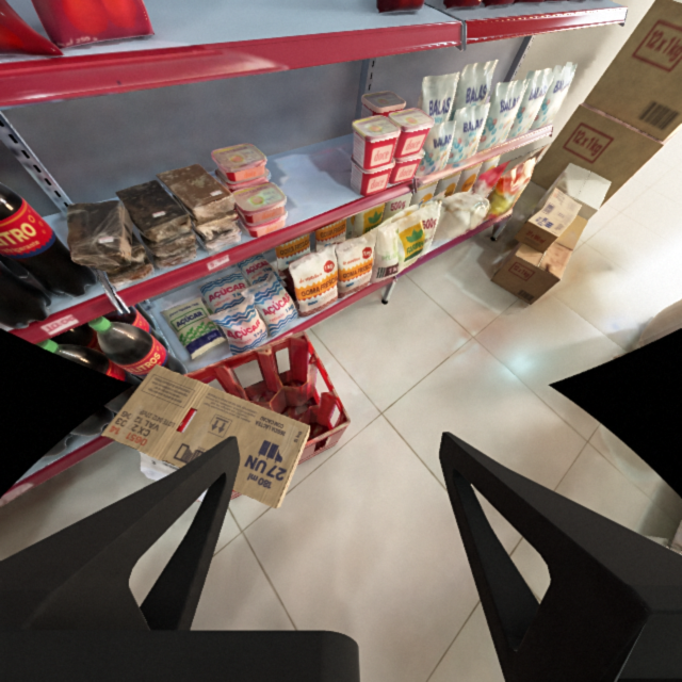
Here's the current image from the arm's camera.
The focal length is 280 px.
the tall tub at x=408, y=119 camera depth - 745 mm
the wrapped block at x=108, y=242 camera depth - 486 mm
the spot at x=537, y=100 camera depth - 1038 mm
